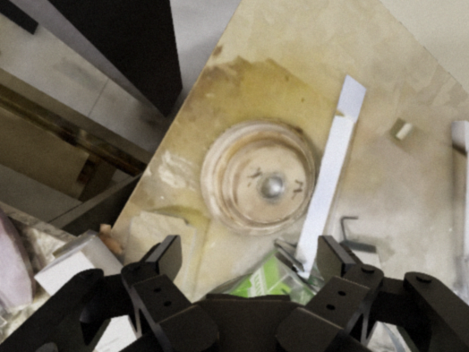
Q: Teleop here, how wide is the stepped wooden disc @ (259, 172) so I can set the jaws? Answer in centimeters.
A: 9.5 centimeters
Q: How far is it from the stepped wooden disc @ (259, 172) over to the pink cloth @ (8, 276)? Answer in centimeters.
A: 27.2 centimeters
